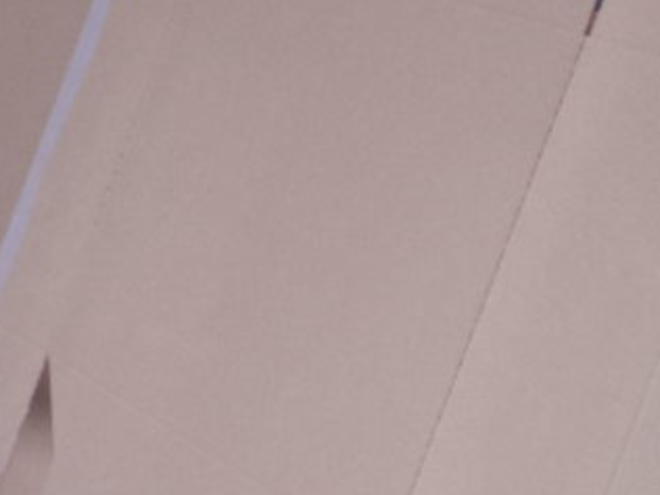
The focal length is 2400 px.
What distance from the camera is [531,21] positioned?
43.54 inches

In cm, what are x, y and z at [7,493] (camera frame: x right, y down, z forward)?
(-19.7, 15.0, 147.1)

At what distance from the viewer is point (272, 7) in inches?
50.65

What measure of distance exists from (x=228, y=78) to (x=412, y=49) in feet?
0.526

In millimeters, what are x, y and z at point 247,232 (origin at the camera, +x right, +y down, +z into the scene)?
(-43, -8, 1244)

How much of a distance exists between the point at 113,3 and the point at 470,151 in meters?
0.378

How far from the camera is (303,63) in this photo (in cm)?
124.7

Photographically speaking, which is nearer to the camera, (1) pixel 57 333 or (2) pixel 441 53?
(2) pixel 441 53

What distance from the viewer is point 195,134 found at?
4.308ft

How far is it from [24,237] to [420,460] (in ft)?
1.399

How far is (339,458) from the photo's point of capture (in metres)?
1.128

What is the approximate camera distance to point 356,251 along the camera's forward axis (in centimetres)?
116.3

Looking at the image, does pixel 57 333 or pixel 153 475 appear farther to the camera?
pixel 57 333

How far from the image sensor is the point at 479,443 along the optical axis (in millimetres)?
1063

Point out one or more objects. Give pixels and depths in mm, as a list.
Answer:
- flat carton (364, 126): 1187 mm

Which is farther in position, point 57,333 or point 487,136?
point 57,333

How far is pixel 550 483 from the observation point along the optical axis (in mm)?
1037

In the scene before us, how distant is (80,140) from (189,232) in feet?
0.492
